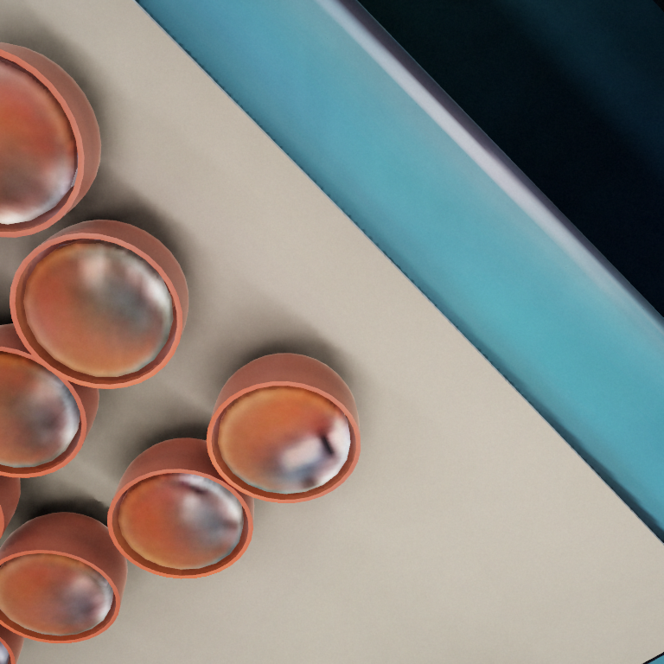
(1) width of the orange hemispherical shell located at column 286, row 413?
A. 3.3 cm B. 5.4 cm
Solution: B.
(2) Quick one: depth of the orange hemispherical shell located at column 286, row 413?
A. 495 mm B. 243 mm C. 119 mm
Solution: B.
